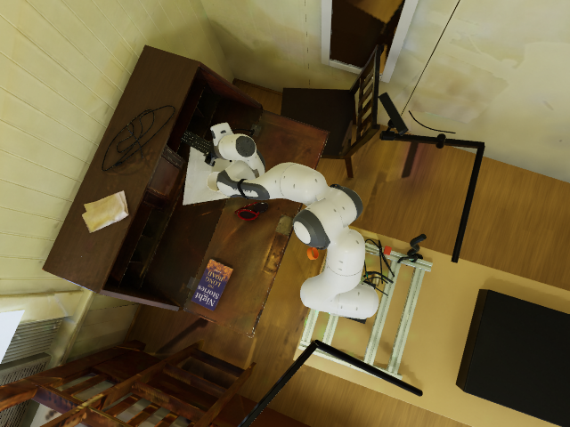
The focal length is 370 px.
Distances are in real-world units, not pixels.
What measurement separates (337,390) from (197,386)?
34.47 inches

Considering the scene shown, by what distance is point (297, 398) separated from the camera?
225.4cm

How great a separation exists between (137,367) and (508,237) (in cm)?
232.4

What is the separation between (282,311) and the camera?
234.7 cm

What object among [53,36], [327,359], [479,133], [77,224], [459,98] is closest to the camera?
[53,36]

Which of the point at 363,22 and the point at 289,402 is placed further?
the point at 289,402

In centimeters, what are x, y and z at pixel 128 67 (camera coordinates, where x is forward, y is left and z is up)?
(155.0, 65.9, 61.8)

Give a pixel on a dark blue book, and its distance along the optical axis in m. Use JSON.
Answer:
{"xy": [211, 296], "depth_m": 1.559}

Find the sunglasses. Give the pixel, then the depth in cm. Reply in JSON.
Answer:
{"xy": [263, 206], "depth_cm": 162.9}

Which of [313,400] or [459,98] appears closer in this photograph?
[459,98]

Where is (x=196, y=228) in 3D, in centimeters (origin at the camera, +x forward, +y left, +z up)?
(164.2, 39.6, -6.6)

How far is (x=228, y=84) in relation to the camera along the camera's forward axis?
1.59 m

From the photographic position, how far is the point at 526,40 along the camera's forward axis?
1380 millimetres

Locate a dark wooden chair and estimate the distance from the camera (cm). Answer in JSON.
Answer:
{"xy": [324, 107], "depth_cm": 211.4}

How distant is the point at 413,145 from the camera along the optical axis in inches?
96.22

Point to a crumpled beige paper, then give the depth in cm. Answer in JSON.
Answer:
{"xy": [107, 205], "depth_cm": 143.1}

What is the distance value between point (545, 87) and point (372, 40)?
768mm

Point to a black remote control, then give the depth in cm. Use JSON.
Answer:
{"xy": [193, 141], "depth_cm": 151.0}

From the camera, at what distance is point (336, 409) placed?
2.22 metres

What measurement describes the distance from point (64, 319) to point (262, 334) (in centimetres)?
110.9

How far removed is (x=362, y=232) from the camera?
162.6cm

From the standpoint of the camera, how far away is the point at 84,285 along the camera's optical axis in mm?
1392
